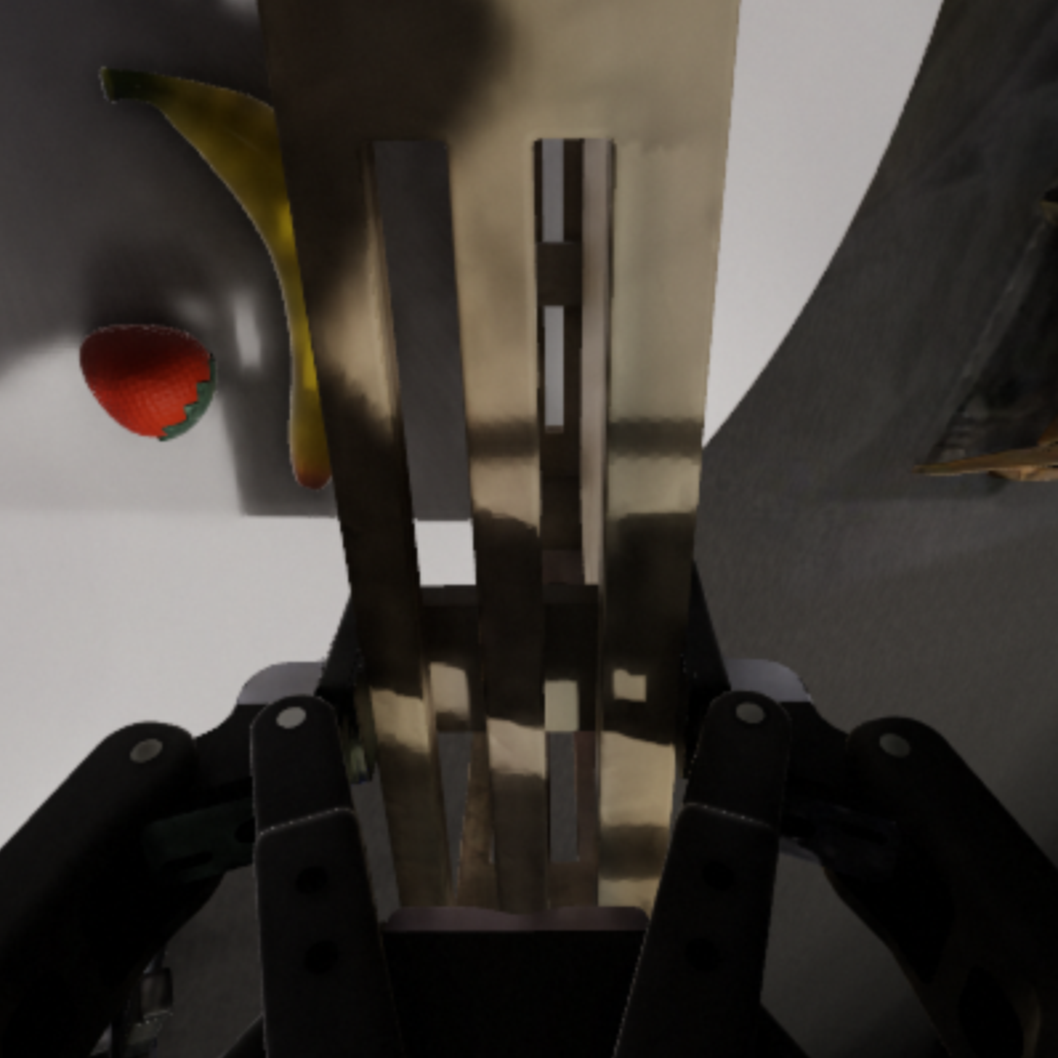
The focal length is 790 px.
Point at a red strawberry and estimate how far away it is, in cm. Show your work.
Pixel: (152, 373)
Edges: (148, 324), (148, 435)
Apparent size = 435 − 324 = 111 px
Real size ≈ 4.2 cm
Distance from the camera = focal length × real size / apparent size = 790 × 4.2 / 111 = 29.9 cm
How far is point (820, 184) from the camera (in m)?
0.47
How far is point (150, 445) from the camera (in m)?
0.34
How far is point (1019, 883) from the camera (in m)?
0.09
